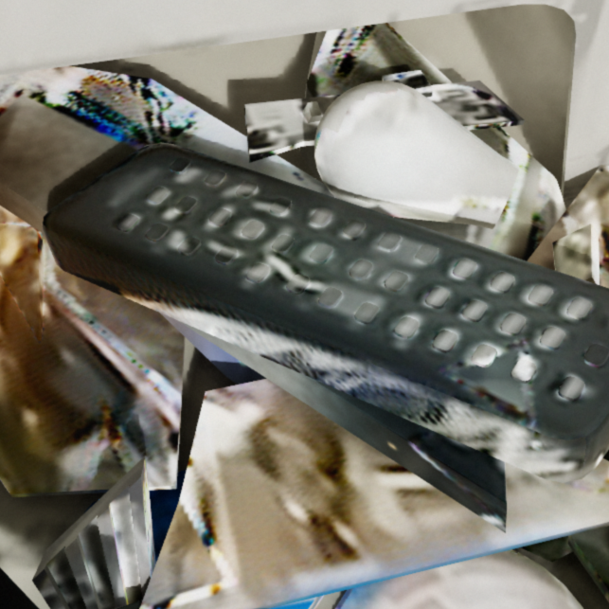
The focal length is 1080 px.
Q: Range to the black remote at (144,238)? I need it in centimeters. Answer in JSON.
A: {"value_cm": 30}
Q: Is the distance from the camera to pixel (482,374) smaller than the distance from the camera to the light bulb at (416,150)? Answer in JSON.
A: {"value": true}
Q: If I'm looking through this camera, how far away is pixel (378,95)? I need it in centimeters. Answer in JSON.
A: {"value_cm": 31}
